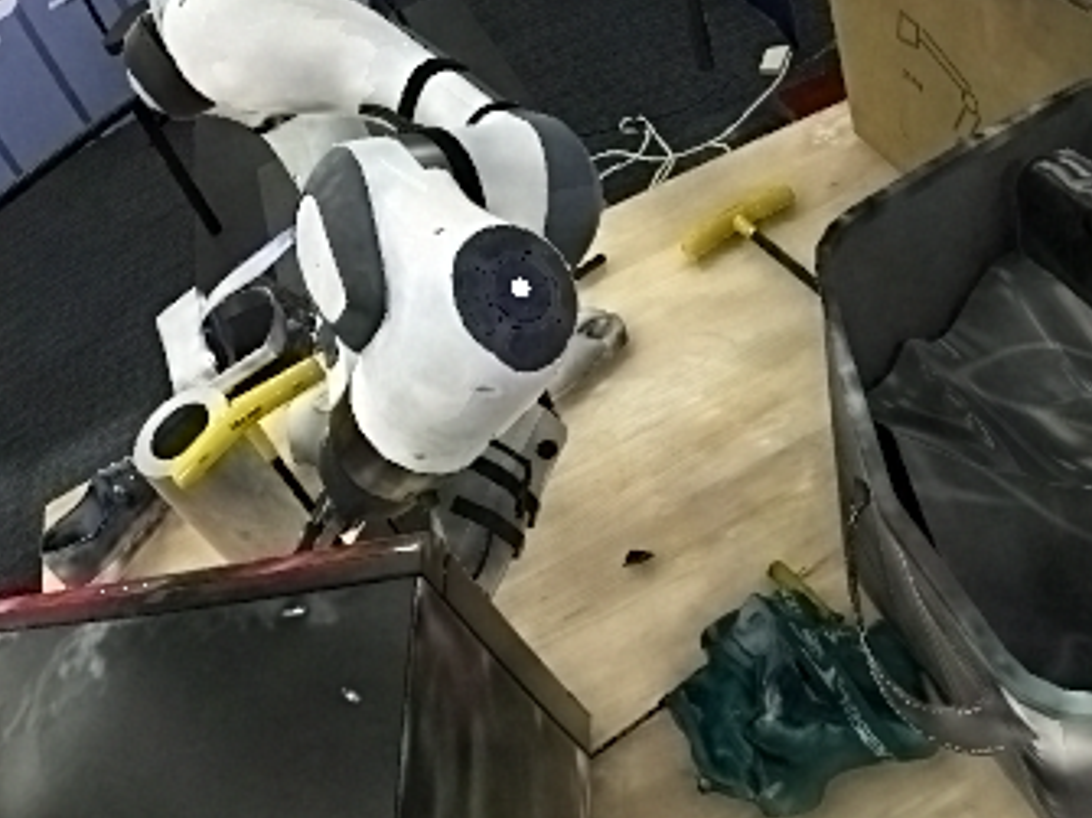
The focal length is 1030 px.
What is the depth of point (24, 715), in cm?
47.6
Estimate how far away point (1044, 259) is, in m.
0.570
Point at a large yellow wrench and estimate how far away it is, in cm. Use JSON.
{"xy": [216, 441], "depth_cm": 62.8}
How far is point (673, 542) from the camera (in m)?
0.806
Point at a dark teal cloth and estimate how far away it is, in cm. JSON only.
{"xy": [774, 731], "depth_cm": 61.4}
